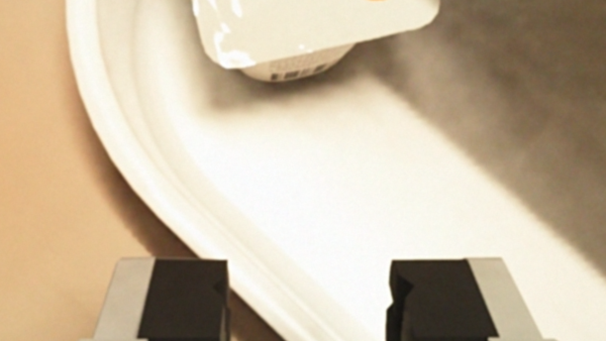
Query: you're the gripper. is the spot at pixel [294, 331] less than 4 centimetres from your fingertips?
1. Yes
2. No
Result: 2
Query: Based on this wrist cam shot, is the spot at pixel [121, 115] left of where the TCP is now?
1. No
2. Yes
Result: 2
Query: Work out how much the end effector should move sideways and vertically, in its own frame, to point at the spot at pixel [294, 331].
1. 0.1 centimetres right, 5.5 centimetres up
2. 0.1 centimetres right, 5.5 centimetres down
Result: 2
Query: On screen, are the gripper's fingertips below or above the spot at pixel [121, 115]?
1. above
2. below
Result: 2
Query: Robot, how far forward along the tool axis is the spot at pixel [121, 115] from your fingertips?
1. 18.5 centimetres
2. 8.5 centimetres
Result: 2
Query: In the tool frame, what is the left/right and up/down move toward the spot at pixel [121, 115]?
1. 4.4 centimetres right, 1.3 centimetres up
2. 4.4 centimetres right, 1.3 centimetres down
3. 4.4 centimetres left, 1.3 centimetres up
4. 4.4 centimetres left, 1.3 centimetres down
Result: 4
